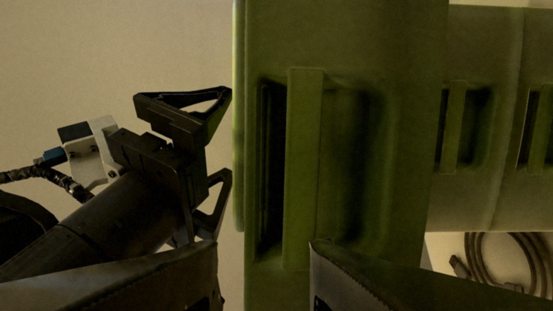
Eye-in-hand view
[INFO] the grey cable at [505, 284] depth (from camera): 31.2 centimetres
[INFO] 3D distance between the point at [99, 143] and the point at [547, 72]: 32.4 centimetres
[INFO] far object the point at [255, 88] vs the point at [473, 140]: The point at [473, 140]
